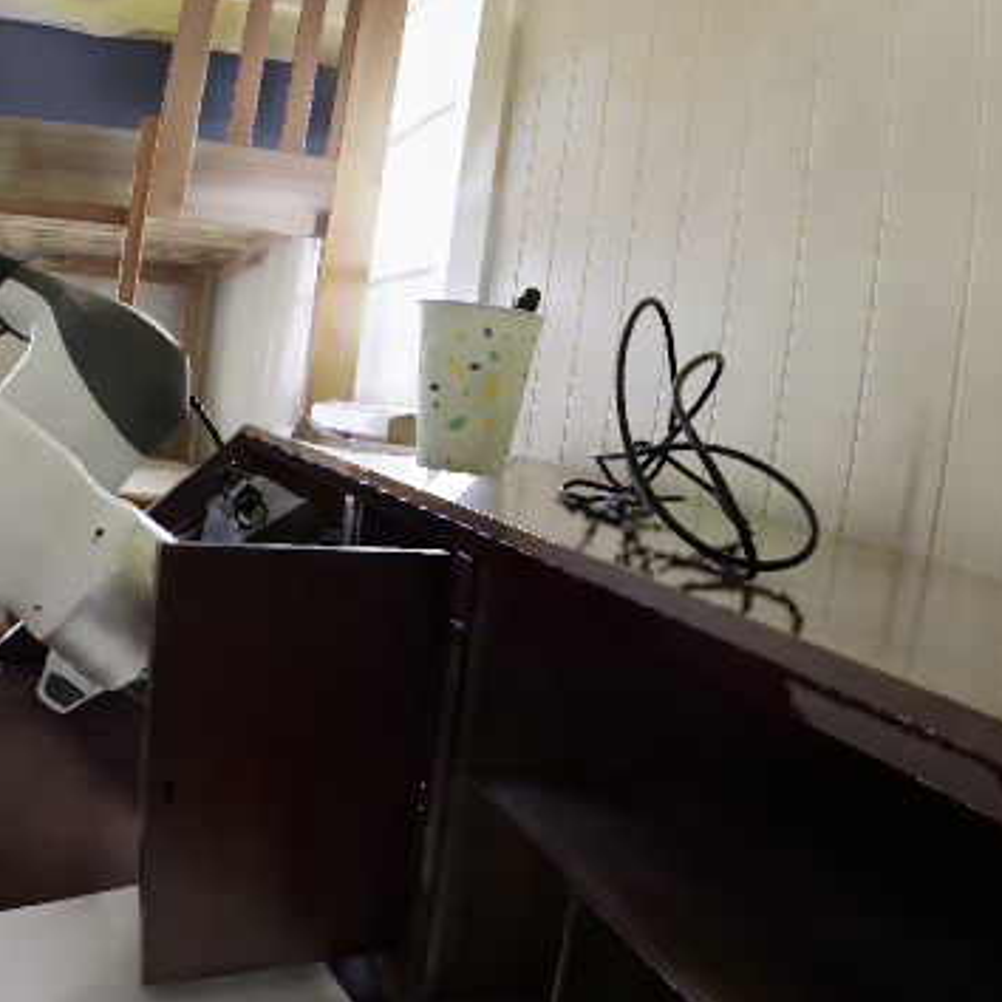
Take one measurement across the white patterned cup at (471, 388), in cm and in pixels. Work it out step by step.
Real span ≈ 6.9 cm
Endpoints: (418, 381), (523, 396)
Span in pixels = sqrt((523 - 418)^2 + (396 - 381)^2) = 106 px
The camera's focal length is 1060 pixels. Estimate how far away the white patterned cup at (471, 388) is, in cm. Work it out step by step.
Depth = focal length * real span / span in pixels = 1060 * 6.9 / 106 = 69.0 cm
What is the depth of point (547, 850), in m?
0.407
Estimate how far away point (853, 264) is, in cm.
64.9
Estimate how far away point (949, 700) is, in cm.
21.8
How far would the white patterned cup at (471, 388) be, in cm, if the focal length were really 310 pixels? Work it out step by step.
Depth = focal length * real span / span in pixels = 310 * 6.9 / 106 = 20.2 cm
